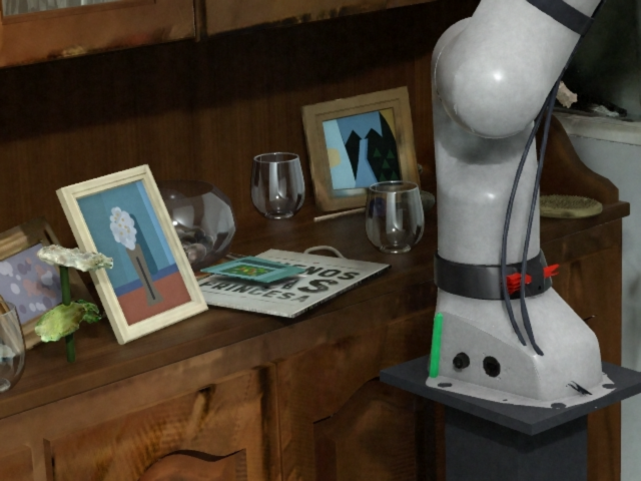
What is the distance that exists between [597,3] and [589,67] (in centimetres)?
103.2

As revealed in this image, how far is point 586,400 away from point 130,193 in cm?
65.7

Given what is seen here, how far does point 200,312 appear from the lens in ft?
6.895

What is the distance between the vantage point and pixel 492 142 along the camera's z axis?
5.887ft

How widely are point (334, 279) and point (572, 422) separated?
18.85 inches

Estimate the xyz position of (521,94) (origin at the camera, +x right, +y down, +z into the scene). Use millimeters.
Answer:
(198, -144, 1648)

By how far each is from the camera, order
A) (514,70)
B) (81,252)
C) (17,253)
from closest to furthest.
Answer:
(514,70), (81,252), (17,253)

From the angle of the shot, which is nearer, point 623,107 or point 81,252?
point 81,252

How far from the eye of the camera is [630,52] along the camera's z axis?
267.7cm

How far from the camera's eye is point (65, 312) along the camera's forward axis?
1918 millimetres

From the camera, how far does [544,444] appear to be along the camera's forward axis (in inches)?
70.57

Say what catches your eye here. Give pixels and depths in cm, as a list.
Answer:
- stemless glass [273,190]: 250.7 cm
- teal card [230,269]: 221.4 cm
- artificial flower [66,326]: 189.8 cm

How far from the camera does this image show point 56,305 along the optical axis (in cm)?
206.9

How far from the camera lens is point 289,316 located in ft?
6.740

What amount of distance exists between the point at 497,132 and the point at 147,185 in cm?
58.7

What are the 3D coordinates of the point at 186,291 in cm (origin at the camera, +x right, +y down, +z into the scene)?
(-16.8, 6.4, 210.1)

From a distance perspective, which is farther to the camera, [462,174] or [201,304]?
[201,304]

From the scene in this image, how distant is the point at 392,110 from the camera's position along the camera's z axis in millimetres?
2630
